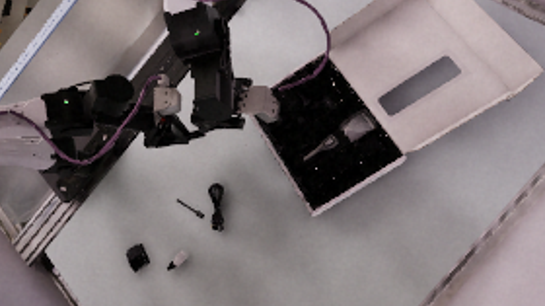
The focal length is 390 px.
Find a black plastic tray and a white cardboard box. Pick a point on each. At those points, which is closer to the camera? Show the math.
Black plastic tray: pixel (300, 104), depth ≈ 82.2 cm
White cardboard box: pixel (444, 67), depth ≈ 73.5 cm
Compare the depths: 73.5 < 82.2
Closer to the camera: white cardboard box
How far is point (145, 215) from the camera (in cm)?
94.9
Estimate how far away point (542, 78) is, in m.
0.734
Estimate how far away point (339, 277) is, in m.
0.776
